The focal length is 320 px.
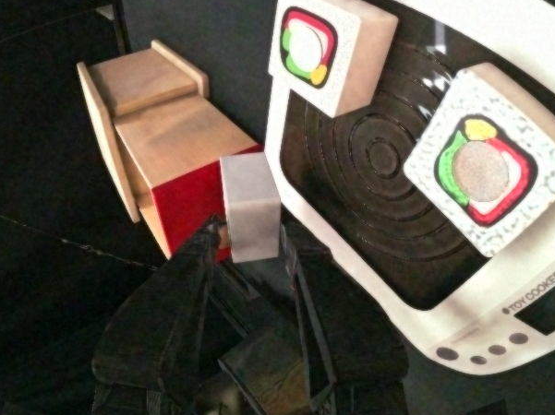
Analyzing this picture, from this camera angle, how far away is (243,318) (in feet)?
1.906

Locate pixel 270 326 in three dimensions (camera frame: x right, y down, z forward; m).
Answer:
(-0.008, 0.143, 0.368)

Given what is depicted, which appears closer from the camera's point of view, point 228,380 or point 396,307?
point 396,307

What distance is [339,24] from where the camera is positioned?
3.22 inches

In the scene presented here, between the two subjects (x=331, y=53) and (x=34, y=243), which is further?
(x=34, y=243)

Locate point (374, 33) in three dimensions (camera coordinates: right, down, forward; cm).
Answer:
(3.0, -5.2, 8.3)

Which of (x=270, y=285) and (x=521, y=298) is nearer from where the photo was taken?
(x=521, y=298)

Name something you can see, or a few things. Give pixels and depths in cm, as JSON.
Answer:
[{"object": "white block", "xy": [262, 232], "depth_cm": 13.3}, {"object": "white sushi slice", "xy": [326, 59], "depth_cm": 9.3}]

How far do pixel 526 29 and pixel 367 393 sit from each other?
10.3cm

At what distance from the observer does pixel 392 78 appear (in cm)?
9.9

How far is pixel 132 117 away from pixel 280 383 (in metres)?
0.290

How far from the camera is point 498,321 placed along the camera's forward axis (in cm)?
10.0

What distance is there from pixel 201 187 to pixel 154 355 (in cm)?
16.0

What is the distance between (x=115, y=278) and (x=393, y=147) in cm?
69.1

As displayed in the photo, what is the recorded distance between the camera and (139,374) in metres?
0.068

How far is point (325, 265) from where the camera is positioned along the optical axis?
107mm

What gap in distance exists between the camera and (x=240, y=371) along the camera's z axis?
11.96 inches

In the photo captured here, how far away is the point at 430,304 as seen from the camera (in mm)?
128
